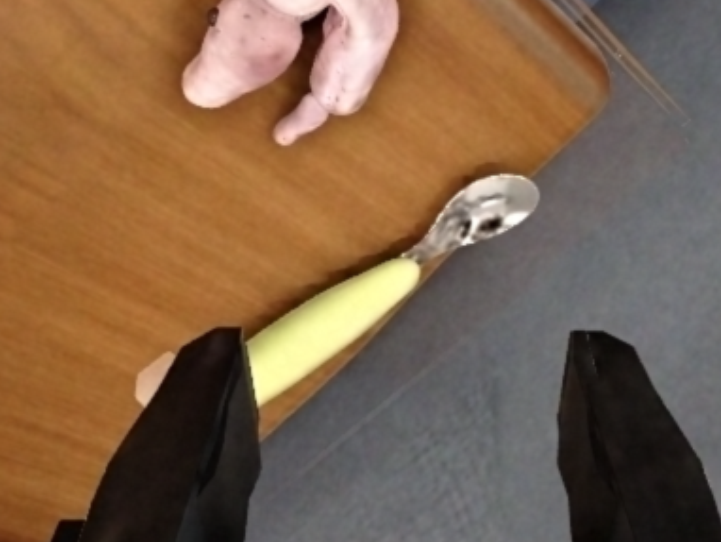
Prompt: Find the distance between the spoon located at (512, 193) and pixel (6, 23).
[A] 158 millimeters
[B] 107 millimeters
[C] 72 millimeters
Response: A

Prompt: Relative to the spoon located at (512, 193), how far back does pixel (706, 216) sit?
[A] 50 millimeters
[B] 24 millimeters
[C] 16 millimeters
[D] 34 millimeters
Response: A

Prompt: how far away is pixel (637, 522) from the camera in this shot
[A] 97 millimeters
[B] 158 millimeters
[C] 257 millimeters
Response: A

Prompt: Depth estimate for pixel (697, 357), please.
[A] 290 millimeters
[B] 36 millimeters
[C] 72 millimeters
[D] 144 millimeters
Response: A

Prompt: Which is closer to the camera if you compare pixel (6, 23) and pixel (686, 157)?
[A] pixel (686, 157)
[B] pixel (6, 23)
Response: B

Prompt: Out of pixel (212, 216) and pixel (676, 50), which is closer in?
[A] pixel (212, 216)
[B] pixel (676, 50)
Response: A

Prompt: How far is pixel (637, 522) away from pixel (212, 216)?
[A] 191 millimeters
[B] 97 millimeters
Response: A

